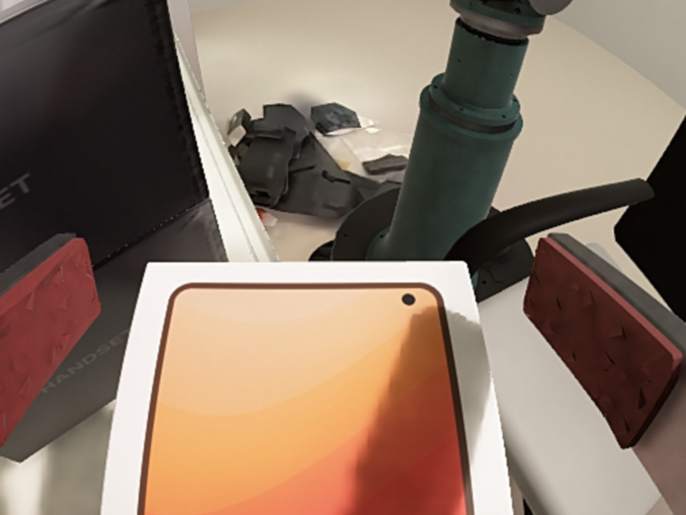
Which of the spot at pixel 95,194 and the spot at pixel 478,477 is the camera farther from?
The spot at pixel 95,194.
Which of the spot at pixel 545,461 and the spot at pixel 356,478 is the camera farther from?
The spot at pixel 545,461.
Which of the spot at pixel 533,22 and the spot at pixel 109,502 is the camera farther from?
The spot at pixel 533,22.
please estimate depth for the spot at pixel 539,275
Approx. 0.072 metres.
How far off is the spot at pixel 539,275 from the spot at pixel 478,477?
Approx. 0.041 metres.
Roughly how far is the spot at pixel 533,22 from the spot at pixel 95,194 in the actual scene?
Approx. 0.479 metres.
